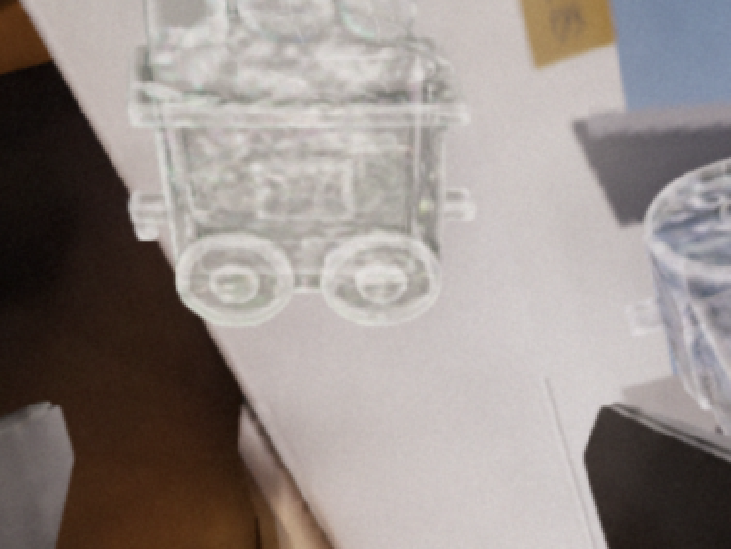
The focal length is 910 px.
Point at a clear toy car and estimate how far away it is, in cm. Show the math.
Pixel: (338, 78)
Opposite edges: (153, 129), (447, 129)
Size in the image = 447 - 153 = 294 px
Real size ≈ 5.0 cm
Distance from the camera = focal length * real size / size in the image = 910 * 5.0 / 294 = 15.5 cm
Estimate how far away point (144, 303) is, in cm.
30.3
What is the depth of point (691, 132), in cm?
19.0
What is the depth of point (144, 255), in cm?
32.5
